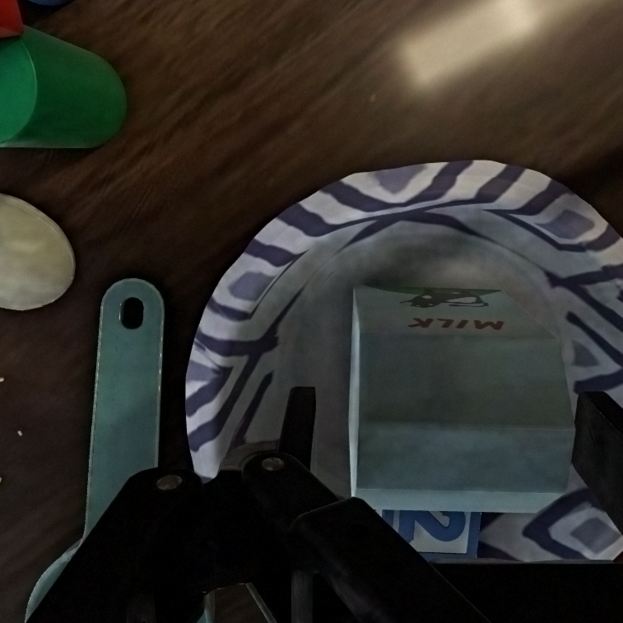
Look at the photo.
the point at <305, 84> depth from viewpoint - 190 millimetres
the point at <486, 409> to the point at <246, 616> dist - 158 millimetres
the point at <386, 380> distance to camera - 144 millimetres
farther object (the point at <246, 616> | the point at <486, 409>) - the point at <246, 616>
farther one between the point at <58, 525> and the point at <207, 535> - the point at <58, 525>
